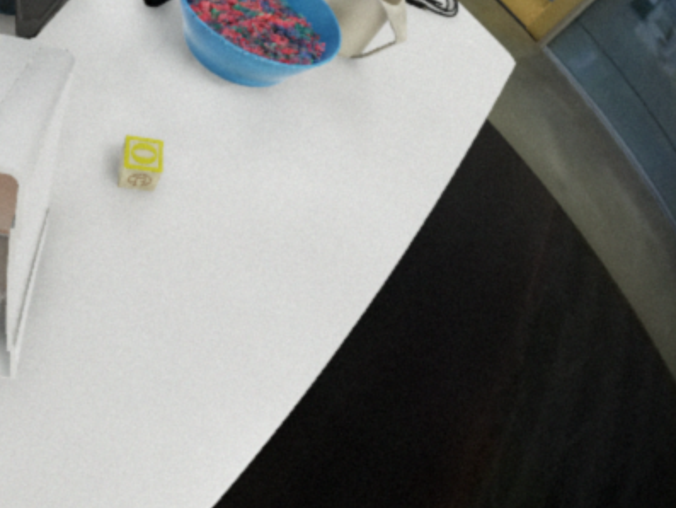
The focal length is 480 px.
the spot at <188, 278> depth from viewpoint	33.5cm
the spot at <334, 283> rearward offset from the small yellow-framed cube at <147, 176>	8.4cm
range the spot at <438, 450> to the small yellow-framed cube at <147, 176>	133.0cm
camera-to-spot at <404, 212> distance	49.5cm
